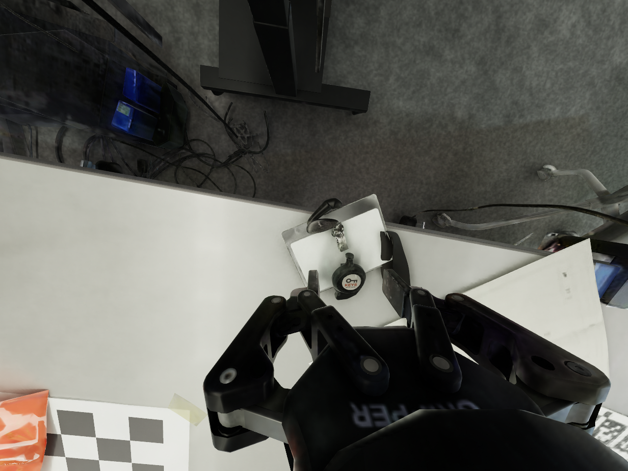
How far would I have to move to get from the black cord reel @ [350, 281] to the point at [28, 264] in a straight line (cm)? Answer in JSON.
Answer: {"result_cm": 30.6}
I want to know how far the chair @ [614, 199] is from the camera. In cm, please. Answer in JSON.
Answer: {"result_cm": 54.6}
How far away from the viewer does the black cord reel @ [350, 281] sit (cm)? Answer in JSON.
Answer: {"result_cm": 16.5}
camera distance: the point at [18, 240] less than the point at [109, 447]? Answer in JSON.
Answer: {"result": true}
